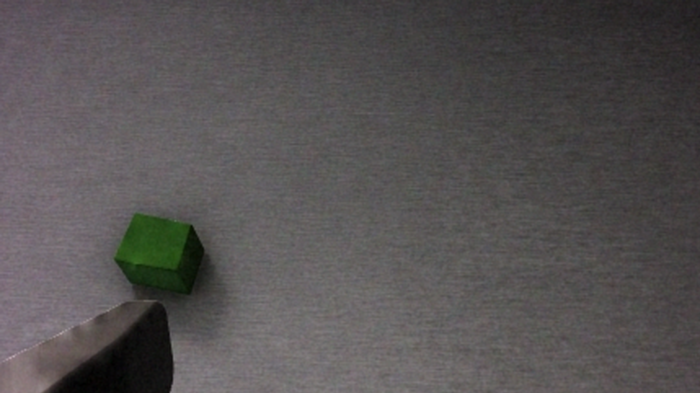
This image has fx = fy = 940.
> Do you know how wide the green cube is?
38 millimetres.
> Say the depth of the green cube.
422 millimetres.
